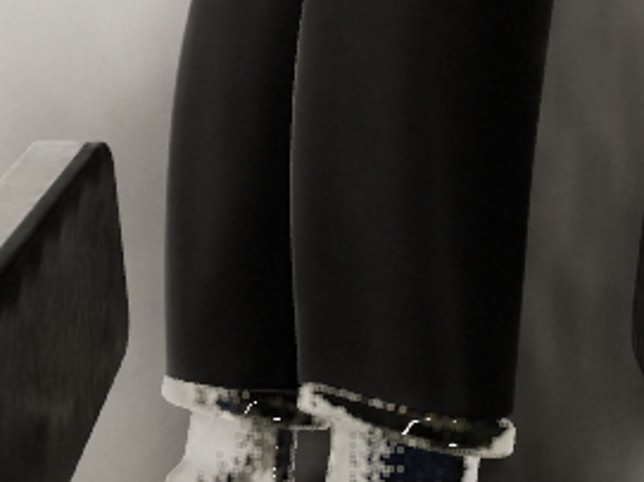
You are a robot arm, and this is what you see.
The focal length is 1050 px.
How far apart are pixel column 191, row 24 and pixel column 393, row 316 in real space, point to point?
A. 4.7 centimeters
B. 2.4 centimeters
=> A
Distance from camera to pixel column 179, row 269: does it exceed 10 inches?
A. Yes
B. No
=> B
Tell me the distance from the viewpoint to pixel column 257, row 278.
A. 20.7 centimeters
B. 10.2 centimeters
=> B
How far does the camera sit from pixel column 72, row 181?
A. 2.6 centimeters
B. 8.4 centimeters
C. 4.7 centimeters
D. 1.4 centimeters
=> B
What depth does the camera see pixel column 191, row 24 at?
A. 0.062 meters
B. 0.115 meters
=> B
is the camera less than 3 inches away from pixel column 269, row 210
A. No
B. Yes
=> A
